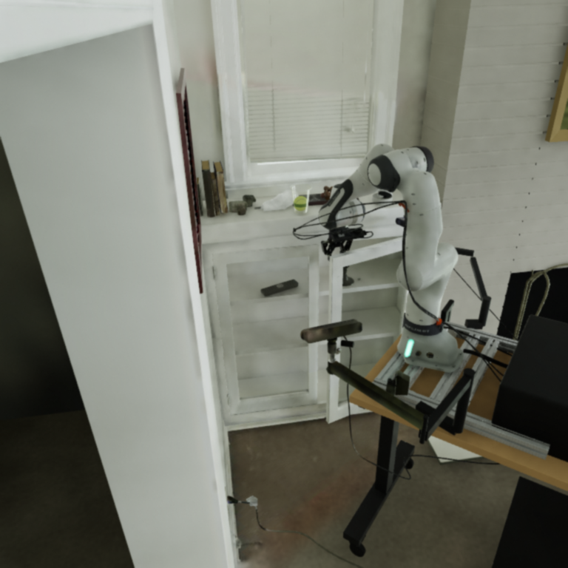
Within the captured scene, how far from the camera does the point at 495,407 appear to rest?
1407mm

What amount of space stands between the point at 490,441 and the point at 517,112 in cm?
136.8

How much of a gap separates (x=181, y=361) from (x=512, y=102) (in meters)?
1.76

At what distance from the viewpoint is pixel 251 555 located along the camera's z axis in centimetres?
206.3

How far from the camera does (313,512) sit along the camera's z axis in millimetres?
2228

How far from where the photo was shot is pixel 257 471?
2430 millimetres

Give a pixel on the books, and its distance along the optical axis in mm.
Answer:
[206,182], 2062 mm

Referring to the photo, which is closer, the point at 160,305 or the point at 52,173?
the point at 52,173

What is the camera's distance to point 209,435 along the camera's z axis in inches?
45.59

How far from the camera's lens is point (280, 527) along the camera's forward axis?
216.7 cm

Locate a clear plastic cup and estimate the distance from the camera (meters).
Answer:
(303, 197), 2.098 meters

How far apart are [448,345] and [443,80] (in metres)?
1.15

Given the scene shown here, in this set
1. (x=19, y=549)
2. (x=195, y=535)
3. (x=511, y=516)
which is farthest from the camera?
(x=19, y=549)

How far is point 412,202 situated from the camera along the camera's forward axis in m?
1.48

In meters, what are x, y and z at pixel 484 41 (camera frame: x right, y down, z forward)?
(0.764, -0.928, 1.874)

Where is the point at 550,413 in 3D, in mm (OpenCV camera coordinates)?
(716, 349, 1318)

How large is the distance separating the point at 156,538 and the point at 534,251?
6.820 feet

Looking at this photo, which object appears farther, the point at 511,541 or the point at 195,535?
the point at 511,541

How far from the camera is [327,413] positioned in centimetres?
254.7

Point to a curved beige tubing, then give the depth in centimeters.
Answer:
(535, 275), 239.4 centimeters
